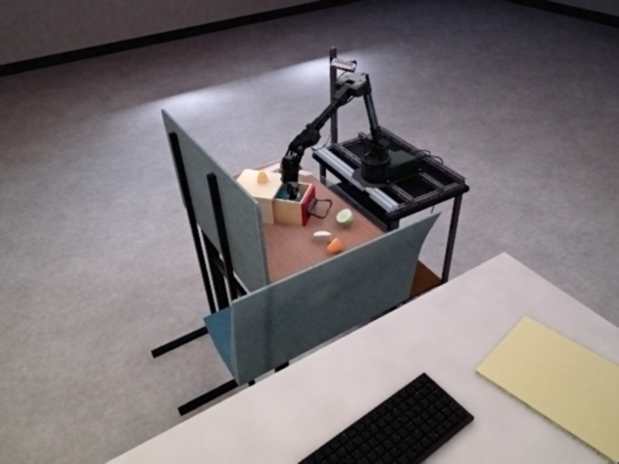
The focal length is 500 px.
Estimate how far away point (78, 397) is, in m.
1.877
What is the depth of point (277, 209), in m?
1.550
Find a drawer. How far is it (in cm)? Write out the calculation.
Position in the image: (291, 209)
Endpoints: (272, 204), (331, 204)
Apparent size = 331 − 272 = 59 px
Real size ≈ 18.8 cm
Distance = focal length × real size / apparent size = 500 × 18.8 / 59 = 159.3 cm
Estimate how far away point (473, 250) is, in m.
2.445
